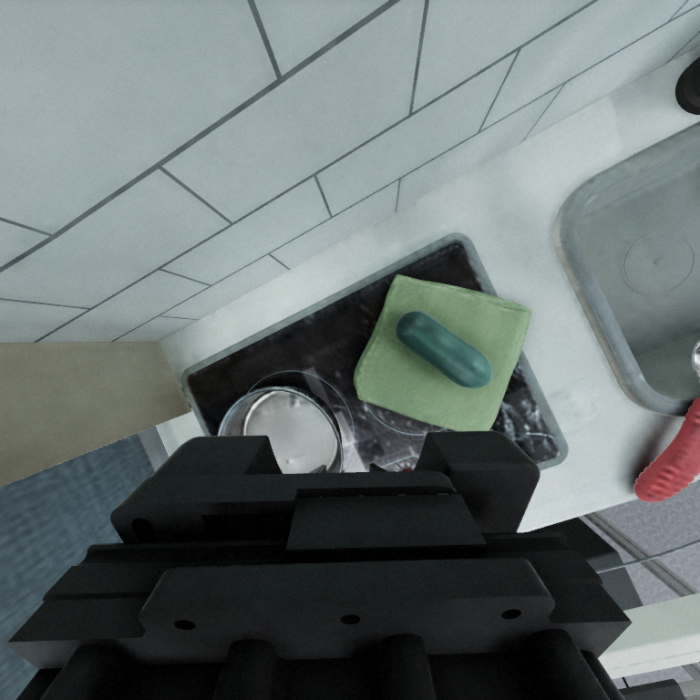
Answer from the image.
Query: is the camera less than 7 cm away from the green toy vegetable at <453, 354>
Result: no
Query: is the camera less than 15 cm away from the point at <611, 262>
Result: no
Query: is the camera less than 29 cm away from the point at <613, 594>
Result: no
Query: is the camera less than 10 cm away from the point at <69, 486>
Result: no
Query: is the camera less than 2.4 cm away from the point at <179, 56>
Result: no
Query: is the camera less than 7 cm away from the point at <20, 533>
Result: no
